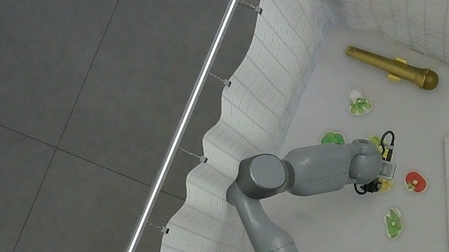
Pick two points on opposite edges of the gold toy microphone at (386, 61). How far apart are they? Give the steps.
True size: about 22.1 cm
Edges: (357, 47), (437, 85)
Apparent size = sqrt((437 - 357)^2 + (85 - 47)^2) = 89 px
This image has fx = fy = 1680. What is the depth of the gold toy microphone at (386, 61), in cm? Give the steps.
Distance = focal length * true size / apparent size = 1680 * 22.1 / 89 = 417.2 cm
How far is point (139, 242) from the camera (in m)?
4.94
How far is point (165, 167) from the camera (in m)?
3.19
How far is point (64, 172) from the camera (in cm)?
498.0
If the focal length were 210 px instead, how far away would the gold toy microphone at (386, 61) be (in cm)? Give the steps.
Distance = focal length * true size / apparent size = 210 * 22.1 / 89 = 52.1 cm
